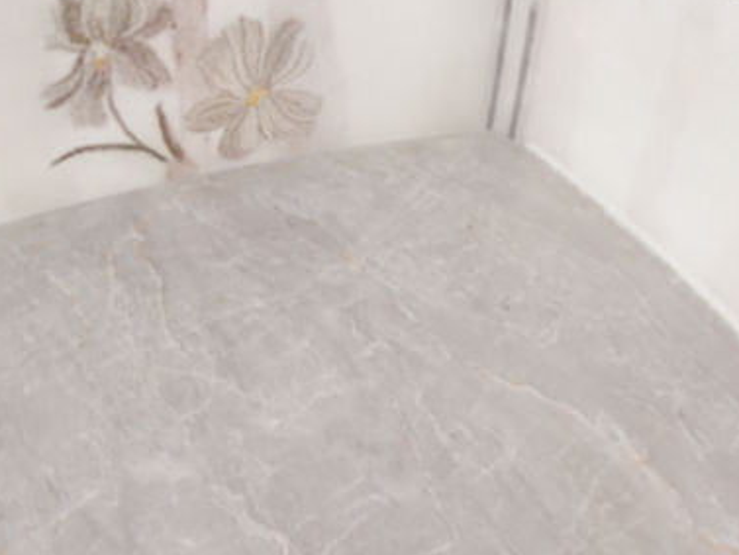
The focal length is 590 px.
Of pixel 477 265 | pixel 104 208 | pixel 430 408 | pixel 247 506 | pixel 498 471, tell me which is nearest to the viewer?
pixel 247 506

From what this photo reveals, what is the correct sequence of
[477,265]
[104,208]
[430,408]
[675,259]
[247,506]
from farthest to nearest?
[675,259] → [104,208] → [477,265] → [430,408] → [247,506]

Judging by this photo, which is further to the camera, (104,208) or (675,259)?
(675,259)

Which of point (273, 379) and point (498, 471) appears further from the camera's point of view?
point (273, 379)

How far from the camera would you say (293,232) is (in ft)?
1.06

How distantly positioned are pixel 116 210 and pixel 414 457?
233 millimetres

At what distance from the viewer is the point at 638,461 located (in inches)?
8.67

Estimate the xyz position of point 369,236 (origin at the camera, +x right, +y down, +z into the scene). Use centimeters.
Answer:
(0.0, -2.3, 32.4)

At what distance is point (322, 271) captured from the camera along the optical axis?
11.69 inches

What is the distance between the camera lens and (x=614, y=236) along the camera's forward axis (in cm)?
35.1

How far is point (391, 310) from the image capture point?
0.28m

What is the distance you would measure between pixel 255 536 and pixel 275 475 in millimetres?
26

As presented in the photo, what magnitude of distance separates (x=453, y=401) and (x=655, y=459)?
3.64 inches

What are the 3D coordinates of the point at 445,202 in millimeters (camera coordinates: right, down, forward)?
(47, -46, 359)

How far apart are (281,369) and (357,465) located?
5.7cm

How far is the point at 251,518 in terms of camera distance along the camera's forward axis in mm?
188

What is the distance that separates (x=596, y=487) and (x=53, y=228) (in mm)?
318

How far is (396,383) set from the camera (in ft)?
0.80

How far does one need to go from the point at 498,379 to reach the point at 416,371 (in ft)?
0.12

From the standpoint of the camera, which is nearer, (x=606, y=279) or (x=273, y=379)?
(x=273, y=379)

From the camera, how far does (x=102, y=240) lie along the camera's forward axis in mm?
307

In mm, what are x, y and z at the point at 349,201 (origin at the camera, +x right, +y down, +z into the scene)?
(-11, -46, 352)

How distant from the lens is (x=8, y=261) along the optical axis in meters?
0.29
